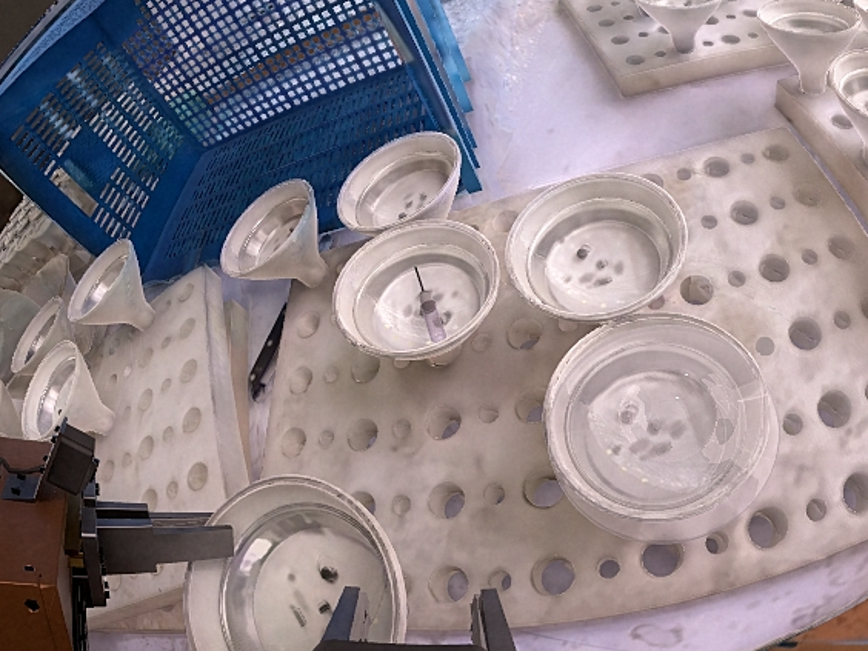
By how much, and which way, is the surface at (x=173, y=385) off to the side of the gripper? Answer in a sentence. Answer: The horizontal offset in the image from the tool tip to the surface at (x=173, y=385) is 0.267 m left.
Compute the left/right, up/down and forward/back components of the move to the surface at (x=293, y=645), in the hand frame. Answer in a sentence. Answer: My fingers reach the surface at (x=293, y=645) once I move 0.064 m left, 0.079 m down and 0.061 m forward.
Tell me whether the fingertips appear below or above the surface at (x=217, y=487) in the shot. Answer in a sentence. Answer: The fingertips appear below the surface at (x=217, y=487) in the shot.
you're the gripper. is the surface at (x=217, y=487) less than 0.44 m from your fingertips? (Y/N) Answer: Y
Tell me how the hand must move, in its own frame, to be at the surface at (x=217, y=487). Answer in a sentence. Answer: The hand-frame displacement from the fingertips to the surface at (x=217, y=487) is 0.177 m left, 0.077 m down and 0.230 m forward.
